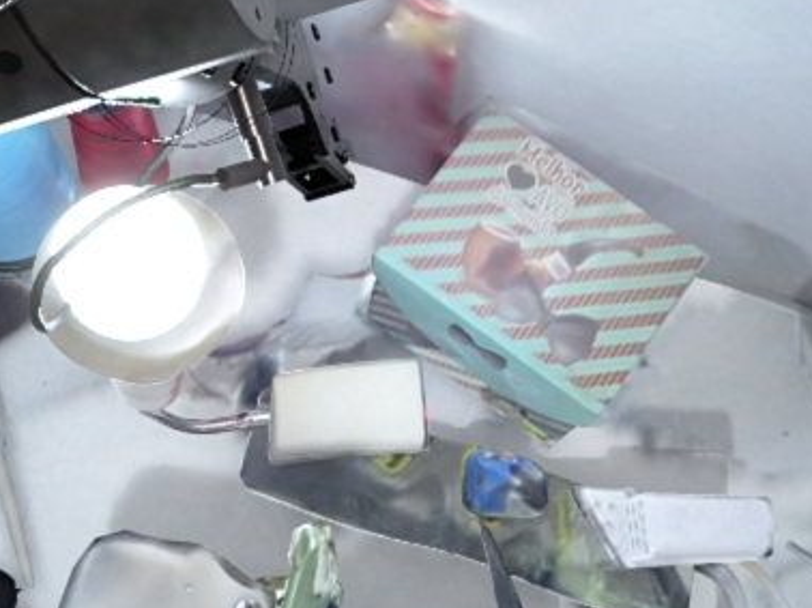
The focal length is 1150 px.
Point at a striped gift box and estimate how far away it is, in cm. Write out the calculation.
Pixel: (587, 288)
Opposite edges: (415, 203), (638, 358)
Size in pixels = √((638 − 415)² + (358 − 203)²) = 272 px
Physical size ≈ 12.9 cm
Depth = focal length × physical size / size in pixels = 1150 × 12.9 / 272 = 54.5 cm
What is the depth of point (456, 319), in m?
0.545
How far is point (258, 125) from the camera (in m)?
0.334
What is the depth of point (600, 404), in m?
0.534
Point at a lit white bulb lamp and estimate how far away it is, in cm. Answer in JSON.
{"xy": [147, 282], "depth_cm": 37.4}
